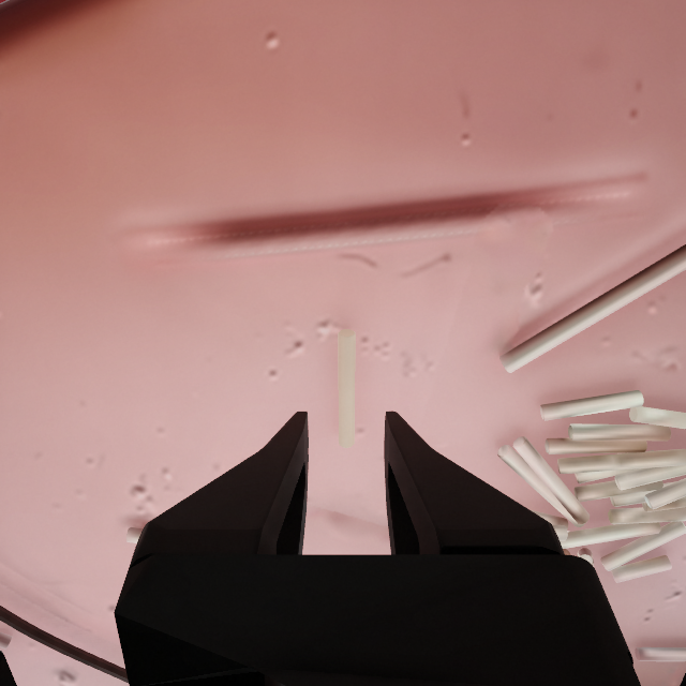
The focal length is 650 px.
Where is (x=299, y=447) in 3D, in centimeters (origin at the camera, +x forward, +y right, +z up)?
(14.9, -1.0, -2.4)

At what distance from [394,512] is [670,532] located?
11.9 cm

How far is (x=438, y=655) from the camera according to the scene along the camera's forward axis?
0.085 m

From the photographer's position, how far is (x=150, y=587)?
0.092 meters

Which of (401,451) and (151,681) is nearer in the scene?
(151,681)

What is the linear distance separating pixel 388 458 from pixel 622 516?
103 mm

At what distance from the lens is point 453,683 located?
8.1cm

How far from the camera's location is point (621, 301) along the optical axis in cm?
17.6

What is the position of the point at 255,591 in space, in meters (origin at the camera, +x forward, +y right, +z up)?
(0.093, -0.013, -0.036)

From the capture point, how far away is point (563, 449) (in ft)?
0.663

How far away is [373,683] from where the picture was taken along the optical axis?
81mm

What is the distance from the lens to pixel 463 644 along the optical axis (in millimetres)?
86

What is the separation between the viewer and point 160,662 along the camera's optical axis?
92 mm

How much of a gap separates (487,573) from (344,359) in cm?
9.8

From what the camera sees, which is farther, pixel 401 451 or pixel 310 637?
pixel 401 451

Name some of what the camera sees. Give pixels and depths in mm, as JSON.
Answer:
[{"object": "long white stick", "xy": [601, 304], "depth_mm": 178}]

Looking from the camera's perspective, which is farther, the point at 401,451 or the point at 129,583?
the point at 401,451

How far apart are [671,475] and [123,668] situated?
21.4cm
